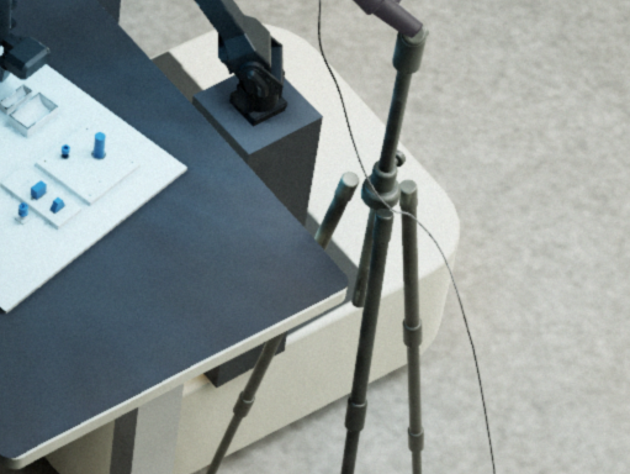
[INFO] depth reading for the light stand at 407,48 (feet): 14.1
[INFO] pixel 564,263-pixel 72,251 closer to camera: pixel 72,251
[INFO] pixel 123,351 depth (feet): 14.6
[INFO] pixel 25,59 camera distance (feet): 15.1
